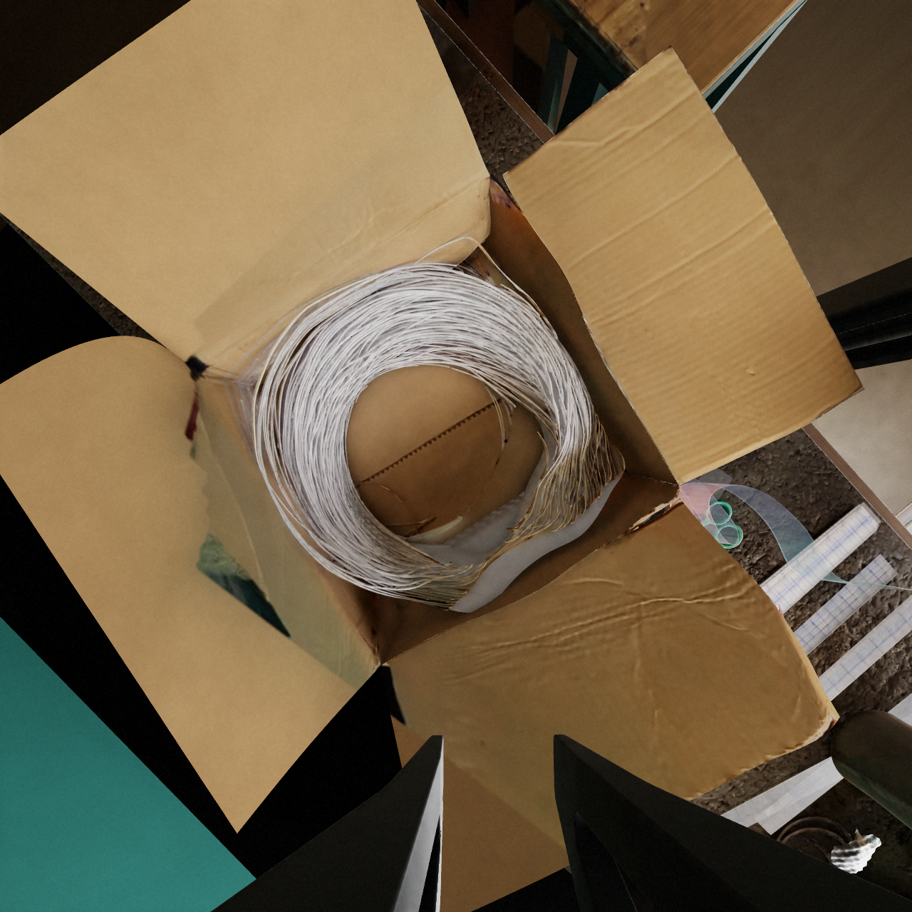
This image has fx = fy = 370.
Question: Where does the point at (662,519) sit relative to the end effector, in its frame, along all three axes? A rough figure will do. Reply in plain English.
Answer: Approximately 6 in to the right, 2 in up and 8 in forward.

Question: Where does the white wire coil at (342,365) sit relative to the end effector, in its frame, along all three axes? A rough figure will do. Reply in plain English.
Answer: Approximately 5 in to the left, 7 in up and 10 in forward.

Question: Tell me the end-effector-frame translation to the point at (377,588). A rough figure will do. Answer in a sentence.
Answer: In the end effector's own frame, reaching the point at (377,588) takes a move of 3 in to the left, 1 in down and 9 in forward.

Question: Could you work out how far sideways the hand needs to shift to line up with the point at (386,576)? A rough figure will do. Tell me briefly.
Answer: 3 in to the left, roughly.

